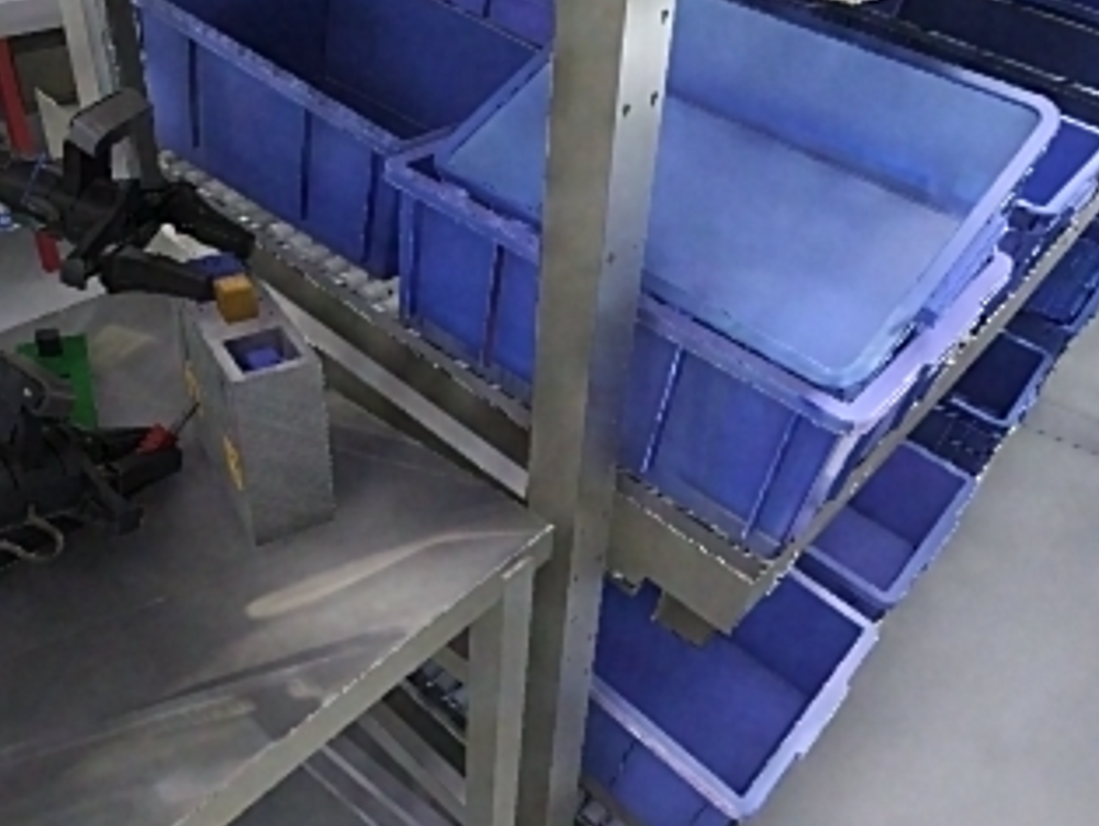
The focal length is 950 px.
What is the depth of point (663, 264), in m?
0.935
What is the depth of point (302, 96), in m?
0.958
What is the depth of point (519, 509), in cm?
78.6
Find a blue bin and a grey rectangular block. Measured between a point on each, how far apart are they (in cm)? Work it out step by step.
Blue bin: at (775, 439), depth ≈ 72.2 cm
Grey rectangular block: at (264, 411), depth ≈ 67.7 cm
Offset across the image ≈ 37.8 cm
Depth offset = 72.2 - 67.7 = 4.5 cm
Straight-line distance = sqrt(offset across the image^2 + depth offset^2) = sqrt(37.8^2 + 4.5^2) = 38.1 cm
